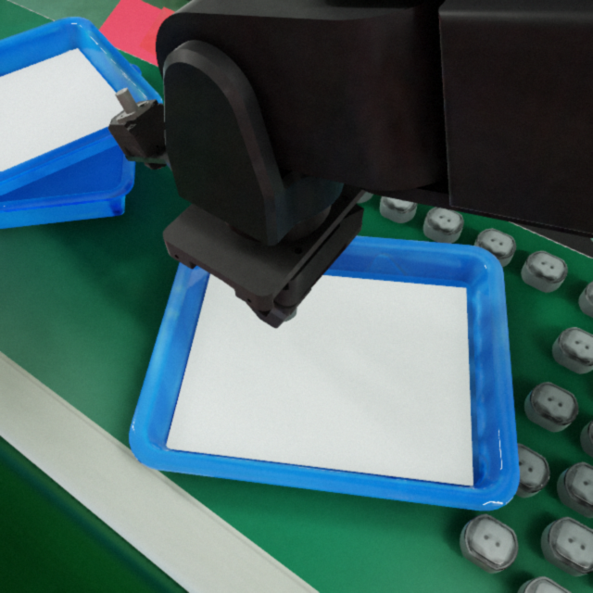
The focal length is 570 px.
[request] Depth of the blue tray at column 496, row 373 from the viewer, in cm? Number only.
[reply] 33.9
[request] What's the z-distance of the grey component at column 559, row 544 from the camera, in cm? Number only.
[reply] 29.6
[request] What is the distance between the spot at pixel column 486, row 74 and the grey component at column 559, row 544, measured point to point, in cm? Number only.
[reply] 25.8
